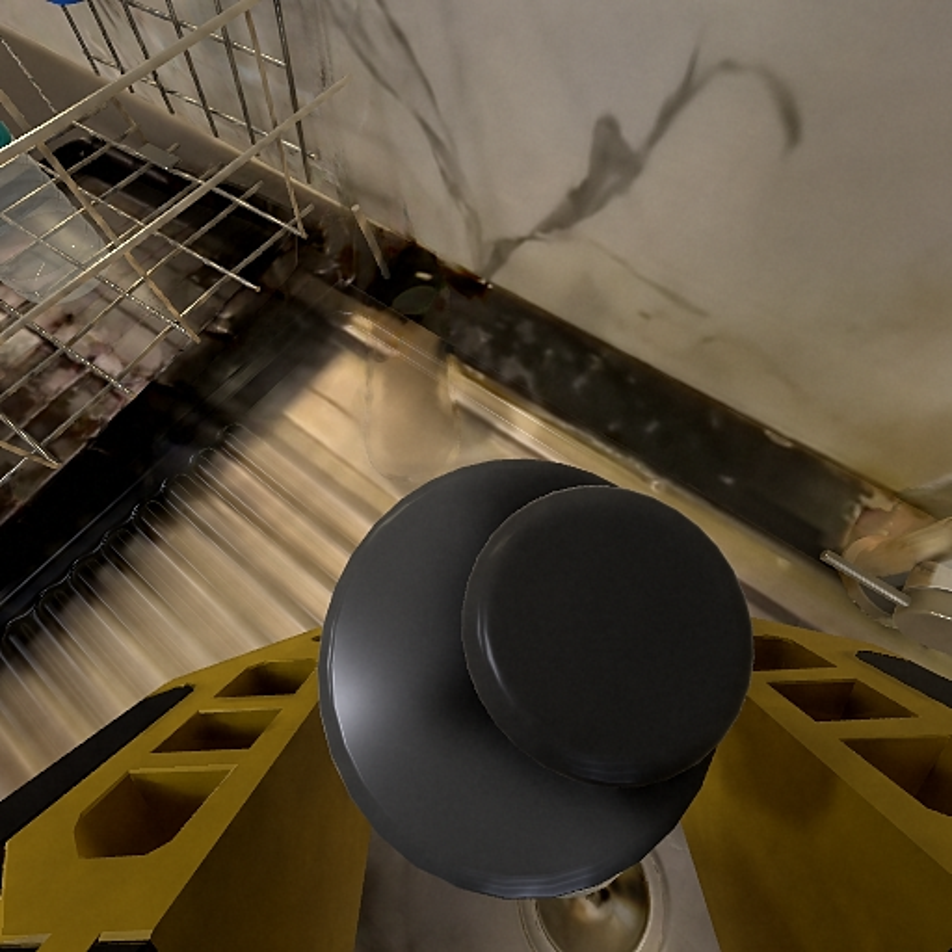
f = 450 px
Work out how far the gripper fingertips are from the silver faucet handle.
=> That's about 8.3 inches.
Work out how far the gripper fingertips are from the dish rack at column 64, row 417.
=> That's about 14.2 inches.
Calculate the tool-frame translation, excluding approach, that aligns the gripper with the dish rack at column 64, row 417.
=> It's 11.2 inches to the left and 1.0 inches down.
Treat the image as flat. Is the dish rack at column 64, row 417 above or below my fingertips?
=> In the image, the dish rack at column 64, row 417 is above the fingertips.
